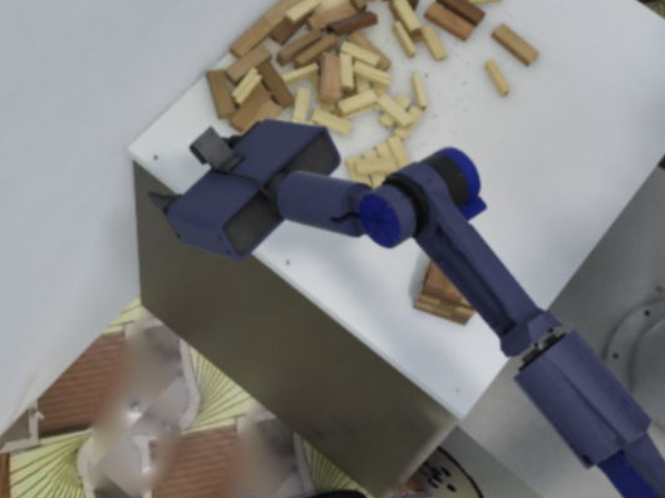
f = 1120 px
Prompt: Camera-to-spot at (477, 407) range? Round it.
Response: The spot at (477, 407) sits about 153 centimeters away.

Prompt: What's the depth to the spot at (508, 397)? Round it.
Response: 154 centimeters or so.

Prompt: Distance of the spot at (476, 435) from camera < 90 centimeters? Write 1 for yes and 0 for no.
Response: 0

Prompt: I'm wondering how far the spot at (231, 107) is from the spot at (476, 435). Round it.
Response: approx 55 centimeters

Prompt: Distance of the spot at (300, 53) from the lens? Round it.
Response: I'd estimate 147 centimeters.

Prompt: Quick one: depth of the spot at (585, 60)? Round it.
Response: Roughly 154 centimeters from the viewpoint.

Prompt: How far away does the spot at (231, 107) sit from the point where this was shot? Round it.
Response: It's 141 centimeters away.

